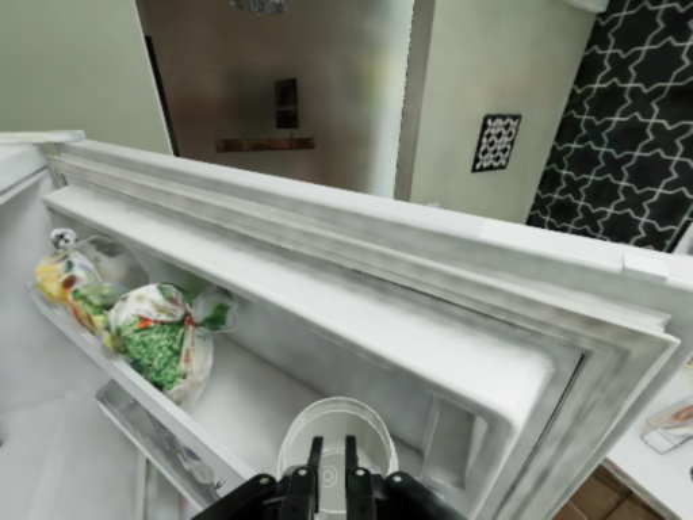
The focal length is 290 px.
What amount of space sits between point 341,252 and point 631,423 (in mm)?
204

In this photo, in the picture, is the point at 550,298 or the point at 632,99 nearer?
the point at 550,298

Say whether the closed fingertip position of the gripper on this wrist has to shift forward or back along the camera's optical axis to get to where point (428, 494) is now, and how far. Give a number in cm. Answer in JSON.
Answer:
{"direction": "back", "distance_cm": 5.9}

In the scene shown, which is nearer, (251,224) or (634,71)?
(251,224)

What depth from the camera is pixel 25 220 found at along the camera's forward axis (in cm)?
46.6

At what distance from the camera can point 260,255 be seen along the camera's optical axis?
26.2 centimetres

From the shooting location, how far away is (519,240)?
0.169m

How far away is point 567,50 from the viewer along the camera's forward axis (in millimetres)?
1084

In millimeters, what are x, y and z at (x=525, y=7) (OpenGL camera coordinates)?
(568, 800, -917)

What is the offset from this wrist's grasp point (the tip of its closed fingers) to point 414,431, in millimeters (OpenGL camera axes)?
(74, -41, -93)

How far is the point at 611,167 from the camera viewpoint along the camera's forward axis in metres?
1.126

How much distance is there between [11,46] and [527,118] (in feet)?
4.745

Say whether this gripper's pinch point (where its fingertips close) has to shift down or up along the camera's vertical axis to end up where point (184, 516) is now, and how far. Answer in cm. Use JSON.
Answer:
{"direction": "down", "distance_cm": 34.1}

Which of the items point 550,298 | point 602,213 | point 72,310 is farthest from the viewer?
point 602,213

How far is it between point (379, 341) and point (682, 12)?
4.898 feet

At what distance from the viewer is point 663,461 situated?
0.739 metres

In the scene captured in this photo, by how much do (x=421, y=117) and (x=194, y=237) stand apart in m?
0.848

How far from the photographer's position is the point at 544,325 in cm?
15.7

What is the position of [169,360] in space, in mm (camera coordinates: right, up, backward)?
(-174, -100, -286)

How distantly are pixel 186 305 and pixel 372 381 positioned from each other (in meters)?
0.216

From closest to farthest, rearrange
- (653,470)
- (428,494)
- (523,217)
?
(428,494), (653,470), (523,217)

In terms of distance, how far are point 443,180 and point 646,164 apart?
719 millimetres

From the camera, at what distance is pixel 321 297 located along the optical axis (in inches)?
8.46

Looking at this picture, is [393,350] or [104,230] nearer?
[393,350]

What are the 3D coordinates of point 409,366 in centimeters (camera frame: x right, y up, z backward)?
(3.7, -6.2, -16.8)

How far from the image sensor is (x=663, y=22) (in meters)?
0.935

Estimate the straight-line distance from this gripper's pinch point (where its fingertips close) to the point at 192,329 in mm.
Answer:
200
